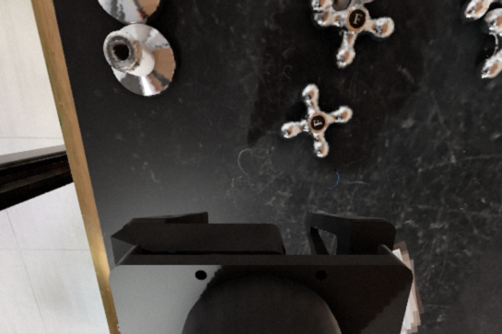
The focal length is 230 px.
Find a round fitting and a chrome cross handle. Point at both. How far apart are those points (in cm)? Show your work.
Round fitting: pixel (147, 78), depth ≈ 20.0 cm
Chrome cross handle: pixel (312, 125), depth ≈ 20.1 cm
Gap in the image plane ≈ 14.8 cm
Depth gap = 20.1 − 20.0 = 0.1 cm
Distance = √(gap in the image plane² + depth gap²) = √(14.8² + 0.1²) = 14.8 cm
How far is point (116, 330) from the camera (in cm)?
30.5
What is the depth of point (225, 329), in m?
0.06
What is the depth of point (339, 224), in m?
0.12
